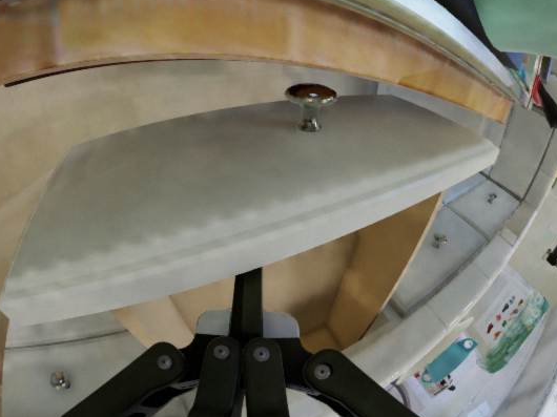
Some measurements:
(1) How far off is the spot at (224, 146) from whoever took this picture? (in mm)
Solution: around 130 mm
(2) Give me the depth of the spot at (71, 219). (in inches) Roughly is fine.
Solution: around 3 in
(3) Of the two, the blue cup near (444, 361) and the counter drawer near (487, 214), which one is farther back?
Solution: the counter drawer
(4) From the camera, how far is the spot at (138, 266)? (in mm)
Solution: around 72 mm
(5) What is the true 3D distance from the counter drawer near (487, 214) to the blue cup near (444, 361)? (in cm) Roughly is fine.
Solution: around 39 cm
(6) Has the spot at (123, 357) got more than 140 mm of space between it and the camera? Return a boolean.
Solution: true
